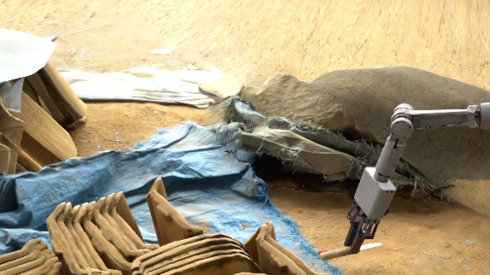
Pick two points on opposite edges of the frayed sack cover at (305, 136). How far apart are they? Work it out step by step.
Physical span ≈ 23.1 cm
Endpoints: (298, 188), (310, 104)
Apparent span = sqrt((310 - 298)^2 + (188 - 104)^2) = 85 px
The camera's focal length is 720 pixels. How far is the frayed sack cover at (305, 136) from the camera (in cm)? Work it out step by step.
Distance from the camera = focal length * physical span / apparent span = 720 * 23.1 / 85 = 195.7 cm
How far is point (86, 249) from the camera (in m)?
1.22
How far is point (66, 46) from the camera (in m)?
2.71
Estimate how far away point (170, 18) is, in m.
2.99
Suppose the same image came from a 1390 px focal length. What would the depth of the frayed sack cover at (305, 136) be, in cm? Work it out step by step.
Distance from the camera = focal length * physical span / apparent span = 1390 * 23.1 / 85 = 377.8 cm
